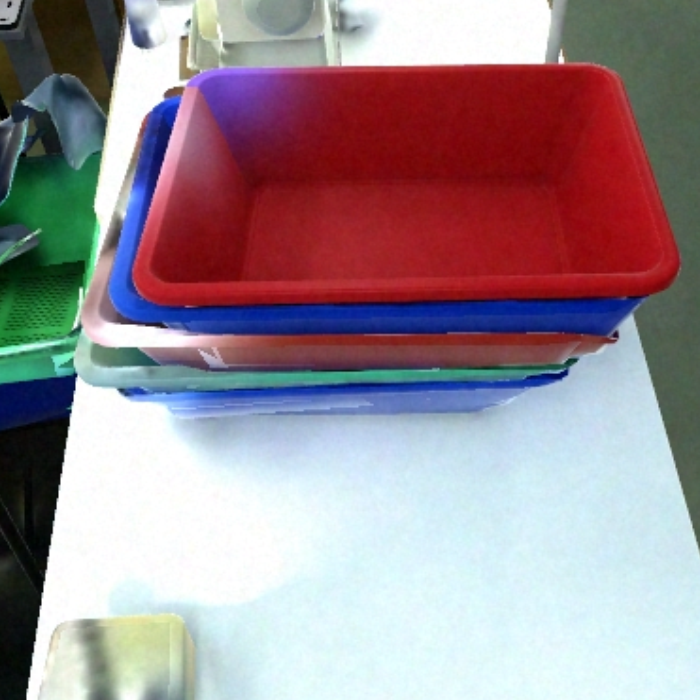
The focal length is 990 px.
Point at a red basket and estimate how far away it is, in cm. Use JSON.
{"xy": [314, 229], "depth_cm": 94.6}
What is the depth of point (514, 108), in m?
0.96
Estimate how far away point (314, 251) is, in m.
0.92
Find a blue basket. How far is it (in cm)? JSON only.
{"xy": [476, 316], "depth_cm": 77.1}
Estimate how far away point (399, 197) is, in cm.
97.8
